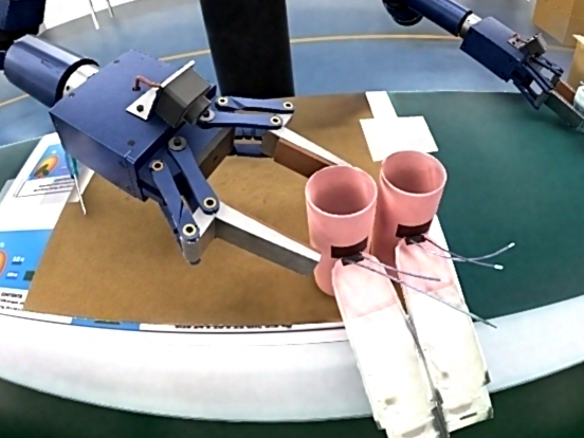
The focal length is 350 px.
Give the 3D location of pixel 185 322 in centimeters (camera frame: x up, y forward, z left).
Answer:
(-7.7, 24.1, 7.8)

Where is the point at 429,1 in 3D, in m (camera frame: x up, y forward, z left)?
(0.305, 0.397, -0.193)

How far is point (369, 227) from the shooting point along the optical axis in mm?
190

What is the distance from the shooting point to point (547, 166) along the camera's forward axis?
305 mm

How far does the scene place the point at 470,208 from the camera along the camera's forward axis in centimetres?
28.2

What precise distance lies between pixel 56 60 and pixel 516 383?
394 mm

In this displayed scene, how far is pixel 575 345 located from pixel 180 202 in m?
0.287

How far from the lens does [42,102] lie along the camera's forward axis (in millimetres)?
208

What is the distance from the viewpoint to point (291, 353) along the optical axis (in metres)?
0.222

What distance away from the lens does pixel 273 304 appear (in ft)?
0.806

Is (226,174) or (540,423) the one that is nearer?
(540,423)

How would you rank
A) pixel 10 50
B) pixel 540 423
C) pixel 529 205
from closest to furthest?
pixel 540 423 < pixel 10 50 < pixel 529 205

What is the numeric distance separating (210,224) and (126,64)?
0.454 feet

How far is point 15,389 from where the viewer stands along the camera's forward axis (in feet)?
0.690

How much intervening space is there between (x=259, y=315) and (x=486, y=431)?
178 mm

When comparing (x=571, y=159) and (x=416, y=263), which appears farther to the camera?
(x=571, y=159)

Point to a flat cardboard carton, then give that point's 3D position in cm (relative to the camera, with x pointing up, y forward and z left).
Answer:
[20,225], at (-1.4, 32.3, 31.9)

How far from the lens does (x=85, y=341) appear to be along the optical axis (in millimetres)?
234
